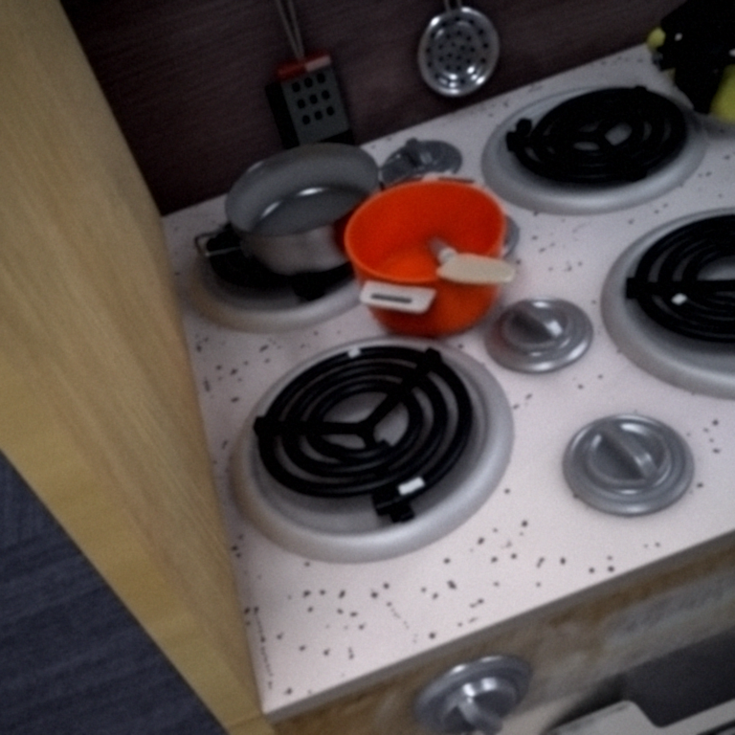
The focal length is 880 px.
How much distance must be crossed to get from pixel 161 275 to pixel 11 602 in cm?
84.1

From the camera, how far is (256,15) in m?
0.557

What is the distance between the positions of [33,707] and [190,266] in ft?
2.426

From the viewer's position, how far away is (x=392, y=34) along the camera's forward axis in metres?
0.590

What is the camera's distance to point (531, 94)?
633mm

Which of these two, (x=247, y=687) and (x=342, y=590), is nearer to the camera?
(x=247, y=687)

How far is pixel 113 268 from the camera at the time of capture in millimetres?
381

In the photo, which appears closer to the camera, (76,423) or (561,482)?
(76,423)

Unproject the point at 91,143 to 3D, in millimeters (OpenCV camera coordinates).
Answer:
(-139, -113, 446)

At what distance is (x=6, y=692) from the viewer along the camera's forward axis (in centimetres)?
108.8

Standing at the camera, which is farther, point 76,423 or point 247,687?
point 247,687

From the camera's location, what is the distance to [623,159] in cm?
53.0

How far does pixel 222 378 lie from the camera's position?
49.2 centimetres

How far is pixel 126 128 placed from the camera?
58.0 centimetres

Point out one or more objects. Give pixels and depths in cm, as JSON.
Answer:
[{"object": "knob", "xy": [626, 483], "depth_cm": 37.4}, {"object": "beige utensil", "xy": [496, 273], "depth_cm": 38.5}, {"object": "grey slotted utensil", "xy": [291, 98], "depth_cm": 58.2}, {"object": "silver slotted skimmer", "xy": [450, 55], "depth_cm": 60.2}, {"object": "silver metal pot", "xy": [296, 185], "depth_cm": 56.6}]

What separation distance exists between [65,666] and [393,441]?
841 millimetres

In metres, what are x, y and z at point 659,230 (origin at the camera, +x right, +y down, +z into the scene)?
(0.160, -0.075, 0.483)

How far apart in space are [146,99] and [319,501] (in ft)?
1.014
